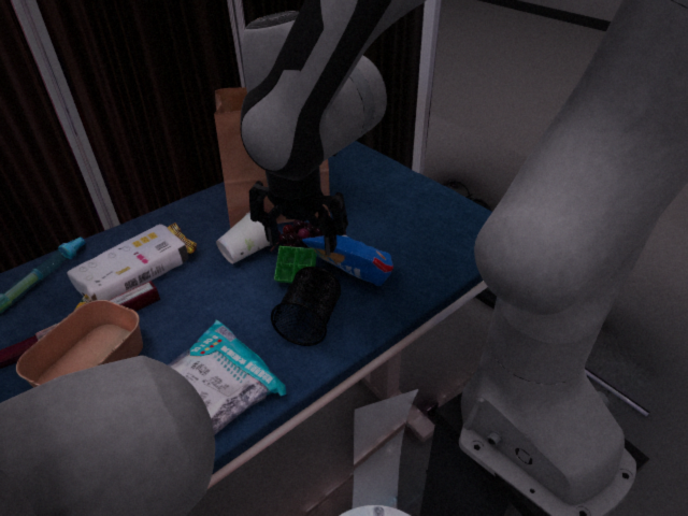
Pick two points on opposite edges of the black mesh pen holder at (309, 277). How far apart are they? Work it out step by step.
Real size ≈ 7.7 cm
Opposite edges: (287, 292), (328, 319)
Size in pixels = √((328 - 287)² + (319 - 292)²) = 49 px
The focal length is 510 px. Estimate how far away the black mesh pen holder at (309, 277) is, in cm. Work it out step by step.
Distance from the camera = focal length × real size / size in pixels = 510 × 7.7 / 49 = 80.1 cm
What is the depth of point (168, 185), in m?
1.36
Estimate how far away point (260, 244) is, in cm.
95.9
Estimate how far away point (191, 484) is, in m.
0.28
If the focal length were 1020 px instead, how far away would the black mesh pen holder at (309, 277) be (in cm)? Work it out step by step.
Distance from the camera = focal length × real size / size in pixels = 1020 × 7.7 / 49 = 160.3 cm
